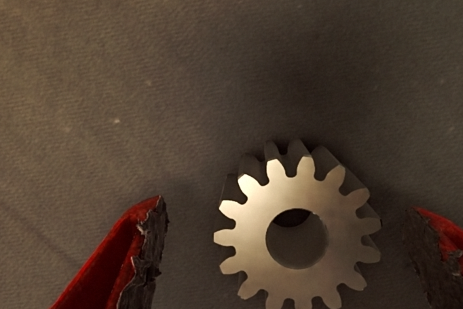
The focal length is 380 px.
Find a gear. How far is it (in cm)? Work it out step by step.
Location: (335, 213)
Opposite edges: (238, 284), (352, 173)
Size in pixels = sqrt((352 - 238)^2 + (284 - 173)^2) = 159 px
True size ≈ 4.2 cm
Depth = focal length * true size / size in pixels = 380 * 4.2 / 159 = 10.0 cm
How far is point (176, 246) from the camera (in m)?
0.122
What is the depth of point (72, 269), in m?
0.124
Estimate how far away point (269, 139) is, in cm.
11.8
